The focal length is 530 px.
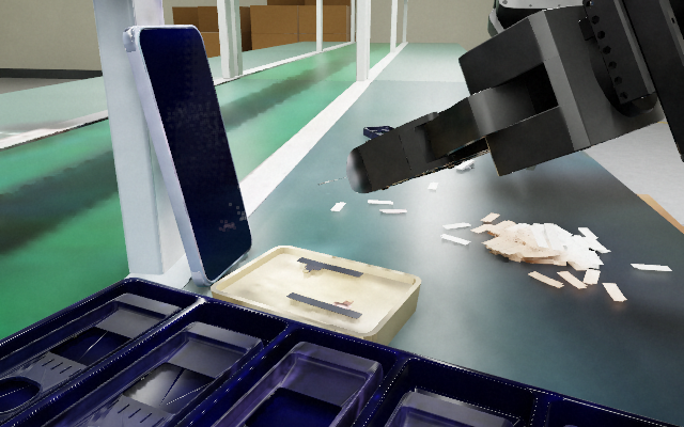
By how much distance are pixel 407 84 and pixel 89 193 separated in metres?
0.987

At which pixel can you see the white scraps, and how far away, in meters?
(580, 265), 0.357 meters

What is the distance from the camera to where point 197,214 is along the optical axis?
12.53 inches

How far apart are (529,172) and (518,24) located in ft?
1.336

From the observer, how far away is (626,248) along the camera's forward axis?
391 mm

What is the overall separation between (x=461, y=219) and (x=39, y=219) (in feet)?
1.168

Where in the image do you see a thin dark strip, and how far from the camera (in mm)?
[317, 265], 319 mm

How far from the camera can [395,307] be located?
271 millimetres

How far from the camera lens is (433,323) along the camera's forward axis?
0.958 feet

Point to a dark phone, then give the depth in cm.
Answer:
(192, 126), 32.3 cm

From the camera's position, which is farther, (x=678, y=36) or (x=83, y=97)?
(x=83, y=97)

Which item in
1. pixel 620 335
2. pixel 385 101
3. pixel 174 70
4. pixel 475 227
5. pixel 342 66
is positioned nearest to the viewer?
pixel 620 335

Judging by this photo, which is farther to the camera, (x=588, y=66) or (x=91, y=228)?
(x=91, y=228)

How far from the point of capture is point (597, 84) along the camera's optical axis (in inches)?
8.00

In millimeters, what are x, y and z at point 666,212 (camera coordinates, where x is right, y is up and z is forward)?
(608, 1, 1000)

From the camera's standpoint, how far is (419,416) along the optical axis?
0.202m

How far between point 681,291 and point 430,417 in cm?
21.9

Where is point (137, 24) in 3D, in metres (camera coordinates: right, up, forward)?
(-0.114, 0.105, 0.296)

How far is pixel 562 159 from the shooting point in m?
0.638

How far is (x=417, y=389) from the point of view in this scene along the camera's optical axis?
0.752 feet
